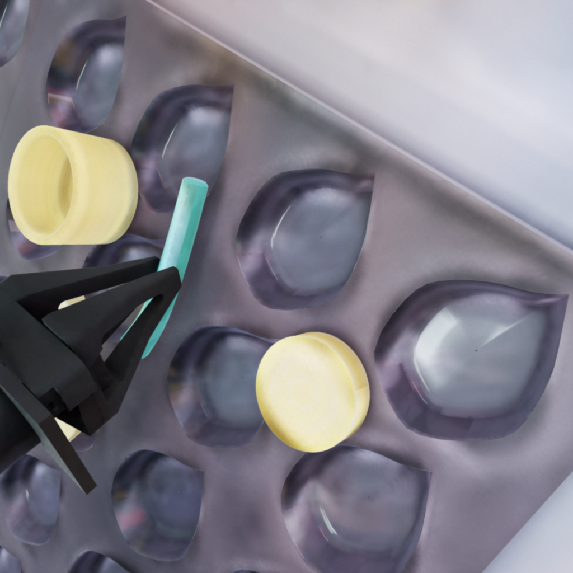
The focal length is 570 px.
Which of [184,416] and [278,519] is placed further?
[184,416]

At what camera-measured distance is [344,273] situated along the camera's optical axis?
0.295m

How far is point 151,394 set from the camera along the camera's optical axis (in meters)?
0.351

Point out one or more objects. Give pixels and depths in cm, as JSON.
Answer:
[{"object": "green rod", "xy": [173, 256], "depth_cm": 30.0}, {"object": "hollow yellow cylinder", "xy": [56, 200], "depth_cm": 36.8}, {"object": "small yellow disc", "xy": [310, 404], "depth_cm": 26.8}]

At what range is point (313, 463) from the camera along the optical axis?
0.995 feet

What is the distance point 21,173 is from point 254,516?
245mm

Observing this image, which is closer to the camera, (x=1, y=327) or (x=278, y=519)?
(x=1, y=327)

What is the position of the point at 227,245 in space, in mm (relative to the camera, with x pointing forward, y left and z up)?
(312, 32, 22)

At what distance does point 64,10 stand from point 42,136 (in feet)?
0.343

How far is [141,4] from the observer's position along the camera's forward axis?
0.336 meters

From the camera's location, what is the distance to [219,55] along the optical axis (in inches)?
12.09

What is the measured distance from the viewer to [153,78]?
33.5 centimetres

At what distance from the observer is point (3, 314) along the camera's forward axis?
25.1 cm

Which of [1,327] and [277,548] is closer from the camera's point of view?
[1,327]

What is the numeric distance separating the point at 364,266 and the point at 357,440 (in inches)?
3.33

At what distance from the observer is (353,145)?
26.7 cm

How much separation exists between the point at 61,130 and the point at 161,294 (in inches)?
4.46

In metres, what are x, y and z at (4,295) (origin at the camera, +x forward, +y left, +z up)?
(0.256, 0.127, -0.004)
